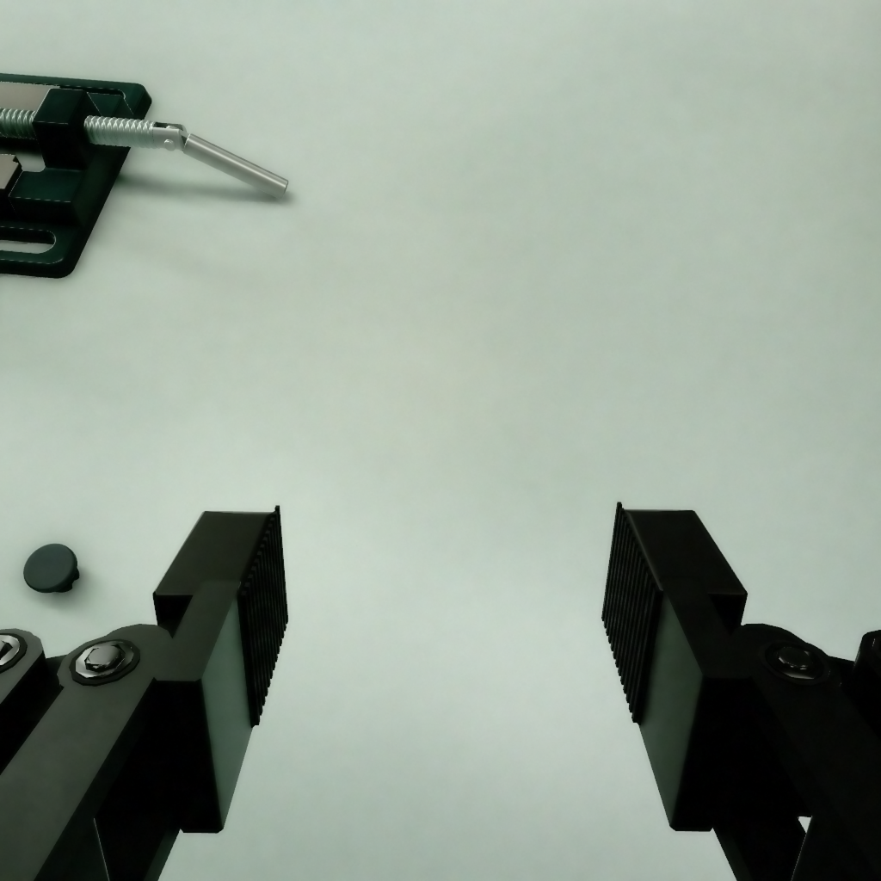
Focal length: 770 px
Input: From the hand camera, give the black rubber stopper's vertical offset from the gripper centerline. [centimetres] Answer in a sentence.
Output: In the gripper's frame, the black rubber stopper sits relative to its pointing line, up or down, at 11.4 centimeters down.
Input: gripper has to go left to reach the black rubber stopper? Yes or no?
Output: yes
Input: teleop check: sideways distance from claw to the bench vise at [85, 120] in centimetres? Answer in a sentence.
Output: In the left-right direction, the bench vise is displaced from the claw by 17.5 centimeters to the left.
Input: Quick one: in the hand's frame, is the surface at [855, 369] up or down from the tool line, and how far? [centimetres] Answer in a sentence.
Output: For the arm to point straight at the surface at [855, 369], its up/down shift in the gripper's frame is 6.5 centimeters down.
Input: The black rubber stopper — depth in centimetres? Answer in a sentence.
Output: The scene depth at the black rubber stopper is 28.7 centimeters.
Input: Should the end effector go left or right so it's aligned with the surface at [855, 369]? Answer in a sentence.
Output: Measured against the claw, the surface at [855, 369] lies right.
